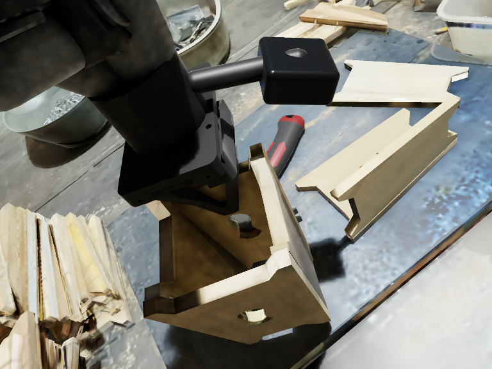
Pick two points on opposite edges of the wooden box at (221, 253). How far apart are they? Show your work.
True span ~ 12.2 cm
Edges: (159, 272), (301, 229)
Apparent span = sqrt((301 - 159)**2 + (272 - 229)**2) = 148 px
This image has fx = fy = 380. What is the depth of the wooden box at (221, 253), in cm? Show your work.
Depth = focal length * true span / apparent span = 380 * 12.2 / 148 = 31.3 cm
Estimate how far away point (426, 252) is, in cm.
36.4
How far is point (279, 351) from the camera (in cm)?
36.4
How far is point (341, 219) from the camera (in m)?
0.417
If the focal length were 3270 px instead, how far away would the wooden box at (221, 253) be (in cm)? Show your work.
Depth = focal length * true span / apparent span = 3270 * 12.2 / 148 = 269.6 cm
